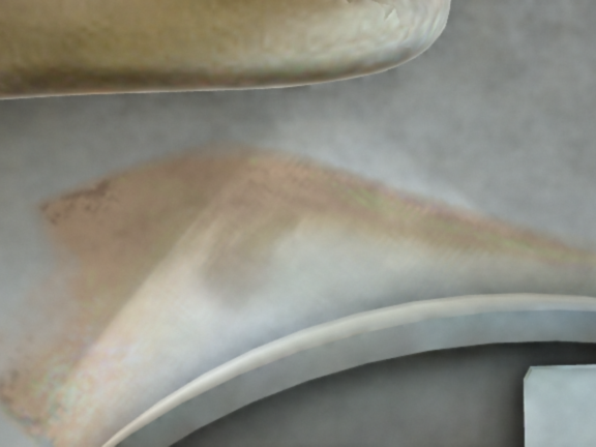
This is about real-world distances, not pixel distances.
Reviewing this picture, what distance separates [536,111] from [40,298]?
0.320 ft

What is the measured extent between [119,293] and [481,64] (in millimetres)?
78

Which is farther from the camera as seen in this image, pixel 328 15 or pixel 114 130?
pixel 114 130

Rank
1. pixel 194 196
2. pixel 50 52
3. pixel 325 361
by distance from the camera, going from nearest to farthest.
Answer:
pixel 50 52
pixel 325 361
pixel 194 196

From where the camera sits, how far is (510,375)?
0.171m

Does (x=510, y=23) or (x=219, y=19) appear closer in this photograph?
(x=219, y=19)

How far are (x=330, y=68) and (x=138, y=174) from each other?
0.076m

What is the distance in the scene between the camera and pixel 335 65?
107 mm

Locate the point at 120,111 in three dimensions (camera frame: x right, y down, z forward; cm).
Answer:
(-3.2, -2.0, 17.2)

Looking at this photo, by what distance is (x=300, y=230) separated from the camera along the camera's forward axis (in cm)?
17.6

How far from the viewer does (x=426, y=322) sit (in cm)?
15.3

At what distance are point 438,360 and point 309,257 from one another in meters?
0.030

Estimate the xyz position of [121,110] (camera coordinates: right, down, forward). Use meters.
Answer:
(-0.032, -0.021, 0.172)

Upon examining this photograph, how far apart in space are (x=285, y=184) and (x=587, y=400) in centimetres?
6.5

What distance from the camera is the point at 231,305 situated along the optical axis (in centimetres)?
17.9

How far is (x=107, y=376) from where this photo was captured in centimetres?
18.2

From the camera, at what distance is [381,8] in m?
0.105

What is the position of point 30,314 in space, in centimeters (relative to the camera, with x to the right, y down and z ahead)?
(-5.1, 1.7, 17.9)

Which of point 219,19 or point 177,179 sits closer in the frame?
point 219,19

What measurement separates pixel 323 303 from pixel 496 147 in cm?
4.3

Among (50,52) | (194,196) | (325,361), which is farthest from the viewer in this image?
(194,196)

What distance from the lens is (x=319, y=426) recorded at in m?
0.174

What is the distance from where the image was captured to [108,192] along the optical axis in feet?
0.574
